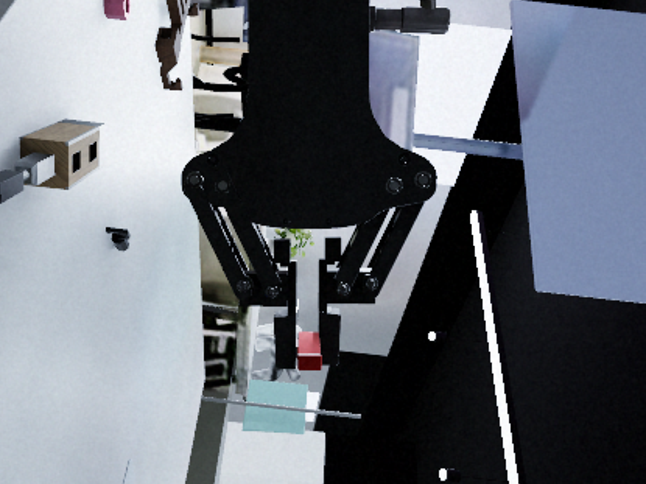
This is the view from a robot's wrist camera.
Going straight from the wooden block at (42, 159) to pixel (374, 184) covers 207 mm.
The z-distance from the camera to pixel (70, 151) is 356 mm.
The wooden block at (42, 159) has a depth from the camera of 339 mm.
The 3D distance between pixel (70, 151) and pixel (210, 182) comes to 171 mm.
The camera's distance to pixel (249, 66) comes out to 221 mm.
